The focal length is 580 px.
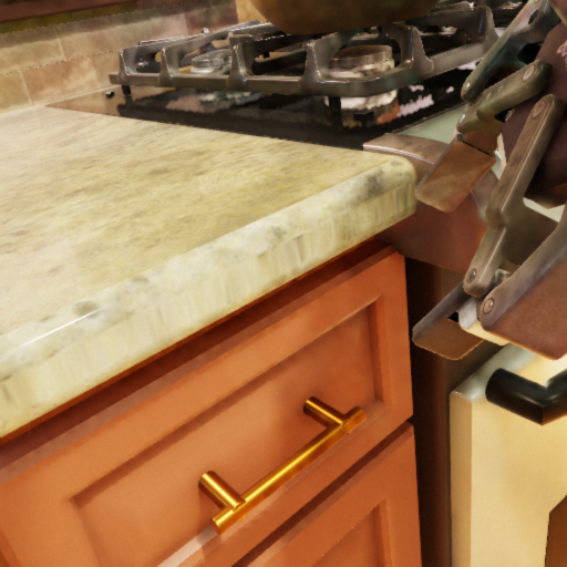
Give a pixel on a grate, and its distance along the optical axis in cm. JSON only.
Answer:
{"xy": [263, 40], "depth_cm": 53.8}

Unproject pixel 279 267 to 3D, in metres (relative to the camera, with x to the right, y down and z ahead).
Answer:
(-0.002, -0.008, 0.287)

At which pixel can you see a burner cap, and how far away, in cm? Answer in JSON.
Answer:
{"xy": [358, 52], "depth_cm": 54.1}

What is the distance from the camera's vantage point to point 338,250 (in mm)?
314

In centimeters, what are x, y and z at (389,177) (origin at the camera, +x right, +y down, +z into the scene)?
(6.0, -6.0, 32.7)

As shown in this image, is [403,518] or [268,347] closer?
[268,347]

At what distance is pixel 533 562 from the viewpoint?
2.014 ft

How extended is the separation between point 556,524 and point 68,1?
0.864 m

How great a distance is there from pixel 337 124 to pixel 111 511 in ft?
0.987

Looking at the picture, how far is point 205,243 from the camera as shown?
10.60 inches

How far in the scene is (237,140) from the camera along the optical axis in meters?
0.438

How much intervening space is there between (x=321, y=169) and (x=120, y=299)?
0.511 feet

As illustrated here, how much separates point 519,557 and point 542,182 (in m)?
0.531

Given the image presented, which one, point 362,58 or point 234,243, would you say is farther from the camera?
point 362,58

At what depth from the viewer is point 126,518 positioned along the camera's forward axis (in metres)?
0.296

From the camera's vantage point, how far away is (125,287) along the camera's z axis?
0.242 meters

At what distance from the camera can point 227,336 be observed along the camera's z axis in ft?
1.015

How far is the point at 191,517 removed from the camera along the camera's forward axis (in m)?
0.324

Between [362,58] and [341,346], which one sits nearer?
[341,346]
